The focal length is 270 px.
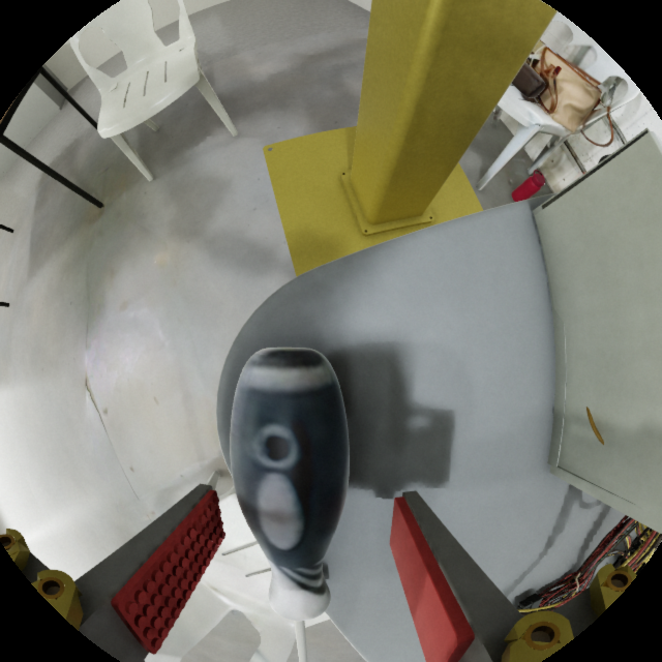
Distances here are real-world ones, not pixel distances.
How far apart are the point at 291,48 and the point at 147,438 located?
2.108 metres

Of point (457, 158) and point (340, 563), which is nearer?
point (340, 563)

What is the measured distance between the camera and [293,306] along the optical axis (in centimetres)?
10.6

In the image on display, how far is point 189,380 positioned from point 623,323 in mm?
980

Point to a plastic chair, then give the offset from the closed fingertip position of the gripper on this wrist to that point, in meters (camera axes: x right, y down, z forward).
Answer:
(530,121), offset (0.582, -0.667, 0.381)

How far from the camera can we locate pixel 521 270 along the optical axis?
0.108 m

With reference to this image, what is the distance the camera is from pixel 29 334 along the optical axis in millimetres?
828

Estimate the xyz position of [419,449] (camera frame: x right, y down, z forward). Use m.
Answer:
(0.037, 0.050, 0.102)

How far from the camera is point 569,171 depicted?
0.722 metres

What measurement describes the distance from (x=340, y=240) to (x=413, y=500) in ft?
1.807

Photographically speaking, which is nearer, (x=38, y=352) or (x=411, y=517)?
(x=411, y=517)

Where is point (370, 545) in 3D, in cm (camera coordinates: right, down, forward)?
(1.9, 10.2, 9.9)

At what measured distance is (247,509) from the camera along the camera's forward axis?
6.7cm

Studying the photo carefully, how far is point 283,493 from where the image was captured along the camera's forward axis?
0.207 feet

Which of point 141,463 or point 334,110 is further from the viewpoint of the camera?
point 334,110

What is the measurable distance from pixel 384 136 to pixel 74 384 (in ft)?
4.688

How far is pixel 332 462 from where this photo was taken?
6.9 centimetres

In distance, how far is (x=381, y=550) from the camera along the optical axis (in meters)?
0.099
